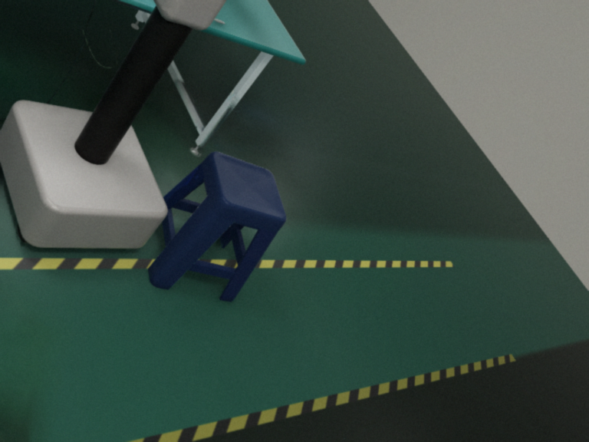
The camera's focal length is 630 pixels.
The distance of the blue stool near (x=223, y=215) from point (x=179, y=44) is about 0.62 meters.
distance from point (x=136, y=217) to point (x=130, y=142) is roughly 0.38 meters
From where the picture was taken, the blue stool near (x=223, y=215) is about 2.27 meters away.
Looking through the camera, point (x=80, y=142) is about 2.22 meters away.
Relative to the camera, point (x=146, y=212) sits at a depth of 2.26 meters.
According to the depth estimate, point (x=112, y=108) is 2.10 meters from the camera.
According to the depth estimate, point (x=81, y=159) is 2.23 meters from the camera.
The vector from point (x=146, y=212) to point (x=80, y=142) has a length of 0.33 meters.
